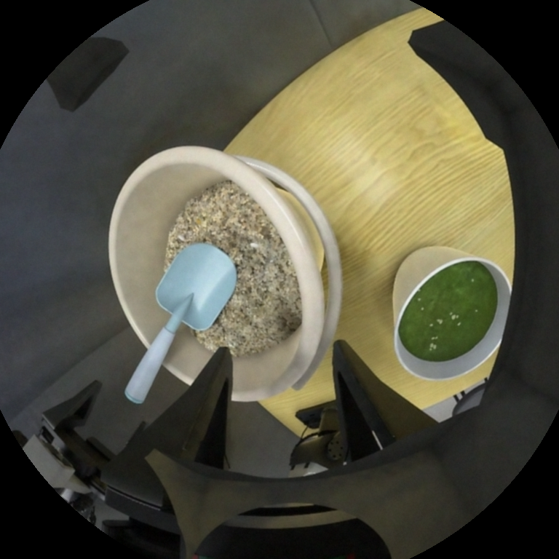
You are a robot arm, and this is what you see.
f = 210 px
Of the two, the light blue utensil at <192, 302> and the spot at <161, 186>, the one nearest the camera is the spot at <161, 186>.
Seen from the camera, of the spot at <100, 244> and the white container at <462, 306> the further one is the spot at <100, 244>.
Of the spot at <273, 387> and the spot at <196, 121>, the camera is closer to the spot at <273, 387>.
Checking the spot at <175, 278> against the spot at <428, 307>, the one with less depth is the spot at <428, 307>.
The camera is separated from the spot at <482, 216> by 7.1 inches.
The Euclidean distance from the white container at <462, 306> to the light blue utensil at <192, 302> measures 11.2 inches.
